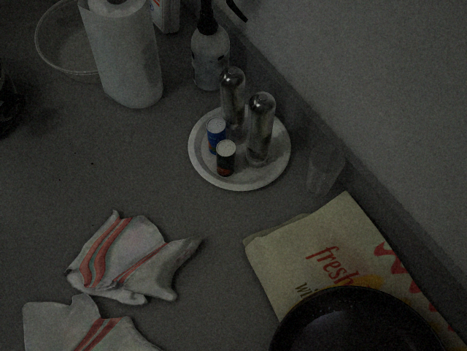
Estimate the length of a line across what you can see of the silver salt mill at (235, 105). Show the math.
Actual size ≈ 5.0 cm
Edges: (220, 105), (244, 105)
Apparent size = 244 − 220 = 24 px
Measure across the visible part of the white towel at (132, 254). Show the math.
Actual size ≈ 17.5 cm
Edges: (117, 301), (146, 217)
Apparent size = √((146 − 117)² + (301 − 217)²) = 89 px
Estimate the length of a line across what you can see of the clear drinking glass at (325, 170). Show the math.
Actual size ≈ 6.4 cm
Edges: (307, 168), (339, 173)
Apparent size = √((339 − 307)² + (173 − 168)²) = 32 px
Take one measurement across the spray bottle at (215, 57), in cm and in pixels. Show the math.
Actual size ≈ 8.4 cm
Edges: (192, 57), (228, 57)
Apparent size = 228 − 192 = 36 px
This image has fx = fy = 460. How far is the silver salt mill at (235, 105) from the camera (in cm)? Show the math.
Distance from the camera = focal length × actual size / apparent size = 460 × 5.0 / 24 = 95.8 cm
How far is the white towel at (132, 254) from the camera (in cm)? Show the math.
Distance from the camera = focal length × actual size / apparent size = 460 × 17.5 / 89 = 90.4 cm
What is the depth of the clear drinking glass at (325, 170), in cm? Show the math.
Distance from the camera = focal length × actual size / apparent size = 460 × 6.4 / 32 = 92.0 cm
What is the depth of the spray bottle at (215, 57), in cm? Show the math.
Distance from the camera = focal length × actual size / apparent size = 460 × 8.4 / 36 = 107.3 cm
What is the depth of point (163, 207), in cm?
98.0
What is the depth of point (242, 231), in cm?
95.6
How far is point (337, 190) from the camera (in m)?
1.003
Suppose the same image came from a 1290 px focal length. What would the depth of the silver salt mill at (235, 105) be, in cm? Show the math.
Distance from the camera = focal length × actual size / apparent size = 1290 × 5.0 / 24 = 268.8 cm
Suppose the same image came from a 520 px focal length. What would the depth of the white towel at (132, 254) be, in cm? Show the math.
Distance from the camera = focal length × actual size / apparent size = 520 × 17.5 / 89 = 102.2 cm
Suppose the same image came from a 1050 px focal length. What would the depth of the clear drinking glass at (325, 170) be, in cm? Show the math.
Distance from the camera = focal length × actual size / apparent size = 1050 × 6.4 / 32 = 210.0 cm
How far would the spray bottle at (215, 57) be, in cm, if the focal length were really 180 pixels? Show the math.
Distance from the camera = focal length × actual size / apparent size = 180 × 8.4 / 36 = 42.0 cm
